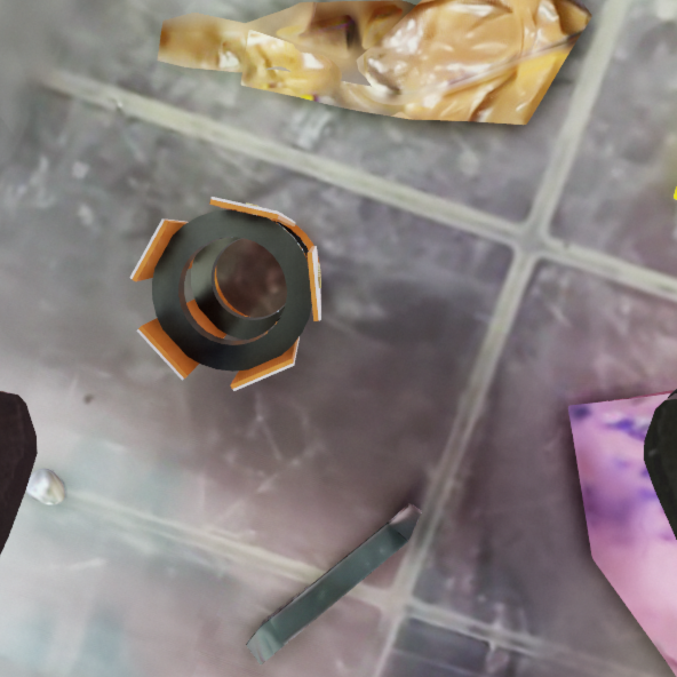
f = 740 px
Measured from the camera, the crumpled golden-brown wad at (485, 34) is 23.3 cm away.
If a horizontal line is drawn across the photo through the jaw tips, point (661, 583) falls below it.
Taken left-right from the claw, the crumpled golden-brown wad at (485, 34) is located 5.2 cm to the right.
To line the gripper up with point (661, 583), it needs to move 12.1 cm to the right.
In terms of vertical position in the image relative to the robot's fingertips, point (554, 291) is further up.
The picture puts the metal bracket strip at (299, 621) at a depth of 27.3 cm.
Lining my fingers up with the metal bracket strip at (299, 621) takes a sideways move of 0.8 cm to the left.
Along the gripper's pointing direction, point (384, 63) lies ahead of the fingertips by 17.4 cm.
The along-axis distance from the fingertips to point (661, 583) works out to 8.1 cm.
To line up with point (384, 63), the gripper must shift right.
